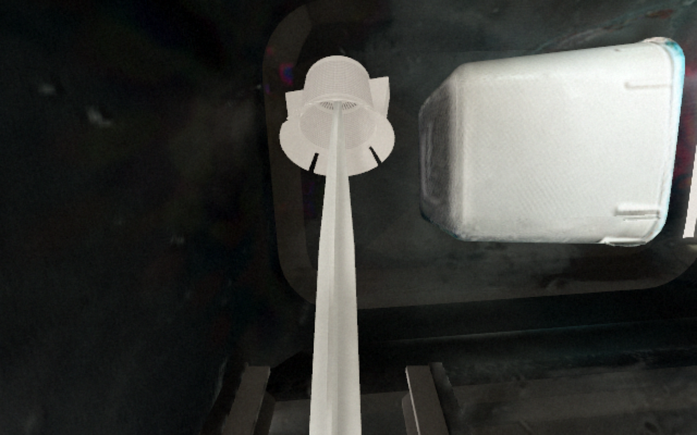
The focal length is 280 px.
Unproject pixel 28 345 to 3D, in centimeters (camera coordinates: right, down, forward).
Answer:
(-9.3, 3.7, 8.3)

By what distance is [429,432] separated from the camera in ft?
0.25

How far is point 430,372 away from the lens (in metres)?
0.09

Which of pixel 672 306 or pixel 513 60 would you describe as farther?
pixel 672 306

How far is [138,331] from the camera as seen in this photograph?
0.12 metres

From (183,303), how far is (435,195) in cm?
18.1

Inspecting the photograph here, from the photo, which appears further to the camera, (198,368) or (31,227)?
(198,368)

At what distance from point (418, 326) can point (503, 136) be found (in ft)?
0.54

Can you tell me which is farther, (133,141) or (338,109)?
(338,109)

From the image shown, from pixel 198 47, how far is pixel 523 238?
222 millimetres

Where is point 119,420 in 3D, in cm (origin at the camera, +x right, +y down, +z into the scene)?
(-8.8, 7.8, 10.8)

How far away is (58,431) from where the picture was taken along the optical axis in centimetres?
8.9

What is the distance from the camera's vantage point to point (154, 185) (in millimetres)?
127

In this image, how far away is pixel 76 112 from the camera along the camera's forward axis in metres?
0.10

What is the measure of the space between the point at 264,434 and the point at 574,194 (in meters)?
0.19

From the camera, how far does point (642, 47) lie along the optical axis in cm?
15.8

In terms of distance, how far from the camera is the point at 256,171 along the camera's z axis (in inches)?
8.63
